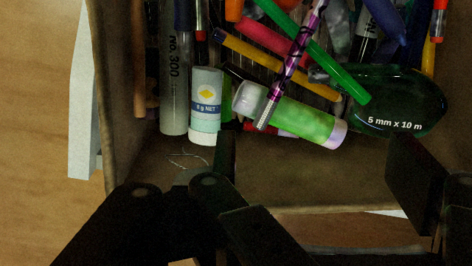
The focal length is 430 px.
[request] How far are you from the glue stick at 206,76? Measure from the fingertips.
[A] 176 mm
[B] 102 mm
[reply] [B]
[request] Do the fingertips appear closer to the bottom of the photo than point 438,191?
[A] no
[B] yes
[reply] [A]
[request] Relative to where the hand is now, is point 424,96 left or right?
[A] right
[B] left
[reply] [A]
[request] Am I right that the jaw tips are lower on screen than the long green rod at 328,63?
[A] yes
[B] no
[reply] [A]
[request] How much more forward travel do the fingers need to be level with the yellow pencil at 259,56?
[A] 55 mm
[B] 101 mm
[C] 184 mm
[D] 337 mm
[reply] [B]
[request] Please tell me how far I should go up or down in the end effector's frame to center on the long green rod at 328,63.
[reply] up: 17 mm
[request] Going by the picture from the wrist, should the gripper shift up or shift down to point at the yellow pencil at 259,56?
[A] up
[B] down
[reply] [A]
